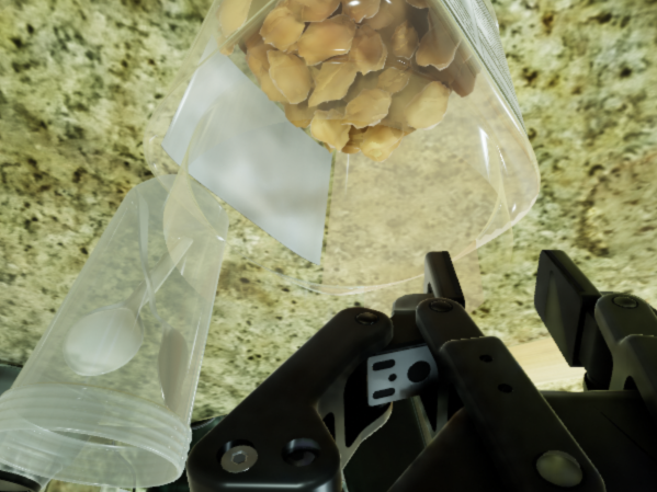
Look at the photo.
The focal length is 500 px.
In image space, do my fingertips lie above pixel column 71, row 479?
yes

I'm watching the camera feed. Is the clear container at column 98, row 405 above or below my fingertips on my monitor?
below

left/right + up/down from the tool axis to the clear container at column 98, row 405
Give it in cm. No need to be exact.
17 cm left and 8 cm down

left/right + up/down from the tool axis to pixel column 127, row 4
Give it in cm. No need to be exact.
17 cm left and 10 cm up

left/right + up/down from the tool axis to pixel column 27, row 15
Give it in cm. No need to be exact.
23 cm left and 9 cm up

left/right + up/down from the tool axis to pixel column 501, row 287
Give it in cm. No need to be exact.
7 cm right and 12 cm down

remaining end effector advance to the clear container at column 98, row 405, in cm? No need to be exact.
3 cm

